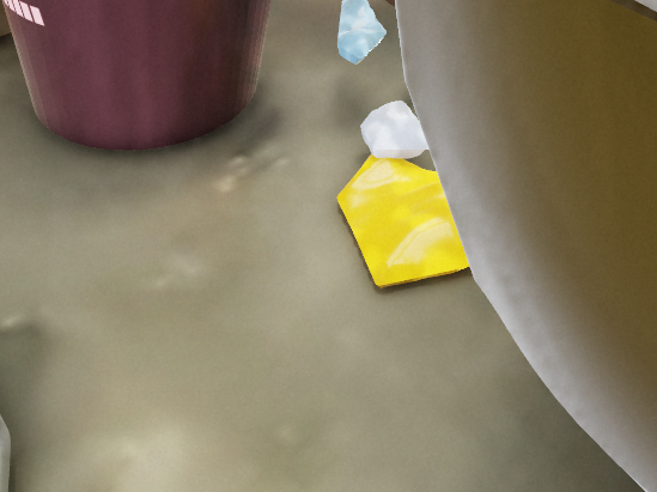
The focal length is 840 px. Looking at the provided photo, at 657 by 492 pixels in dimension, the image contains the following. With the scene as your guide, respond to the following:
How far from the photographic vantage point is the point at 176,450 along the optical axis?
1.008 ft

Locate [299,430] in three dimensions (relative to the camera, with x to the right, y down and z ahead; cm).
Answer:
(-1.1, 6.9, 31.3)

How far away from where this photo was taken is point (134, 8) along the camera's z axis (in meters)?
0.375

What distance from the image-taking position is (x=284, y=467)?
0.988 ft

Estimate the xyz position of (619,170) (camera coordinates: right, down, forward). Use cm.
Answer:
(5.5, -1.4, 15.8)

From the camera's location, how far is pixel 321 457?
0.997 feet

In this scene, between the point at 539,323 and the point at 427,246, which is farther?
the point at 427,246

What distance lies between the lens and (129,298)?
0.364m

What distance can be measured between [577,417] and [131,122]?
284 mm

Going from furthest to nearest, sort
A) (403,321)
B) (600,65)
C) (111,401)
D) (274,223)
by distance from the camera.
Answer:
1. (274,223)
2. (403,321)
3. (111,401)
4. (600,65)

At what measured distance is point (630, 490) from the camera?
0.959 ft

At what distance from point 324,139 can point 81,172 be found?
0.127m

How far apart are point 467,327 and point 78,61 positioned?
0.727ft

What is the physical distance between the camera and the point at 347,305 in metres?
0.359

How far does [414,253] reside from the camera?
37.0cm

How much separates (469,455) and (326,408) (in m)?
0.057

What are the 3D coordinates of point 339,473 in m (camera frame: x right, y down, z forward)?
(0.004, 0.081, 0.299)

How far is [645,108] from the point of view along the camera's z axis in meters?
0.146

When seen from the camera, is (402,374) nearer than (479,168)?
No

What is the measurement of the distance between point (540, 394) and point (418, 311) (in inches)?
2.45

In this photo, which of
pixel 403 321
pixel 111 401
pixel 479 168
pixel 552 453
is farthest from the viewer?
pixel 403 321

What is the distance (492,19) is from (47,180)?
30.9 centimetres

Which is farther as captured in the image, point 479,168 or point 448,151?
point 448,151
